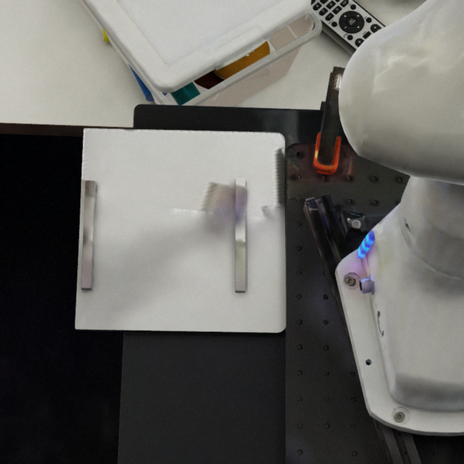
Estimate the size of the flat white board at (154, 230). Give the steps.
True size ≈ 20.2 cm
Endpoints: (79, 229), (285, 232)
Size in the image = √((285 − 79)² + (232 − 229)²) = 206 px
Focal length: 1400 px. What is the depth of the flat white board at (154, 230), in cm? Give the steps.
Depth = focal length × true size / size in the image = 1400 × 20.2 / 206 = 137.3 cm
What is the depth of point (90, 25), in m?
1.636
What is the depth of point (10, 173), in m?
2.379
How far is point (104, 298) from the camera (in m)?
1.351
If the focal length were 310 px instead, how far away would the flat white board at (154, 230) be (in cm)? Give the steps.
Depth = focal length × true size / size in the image = 310 × 20.2 / 206 = 30.4 cm
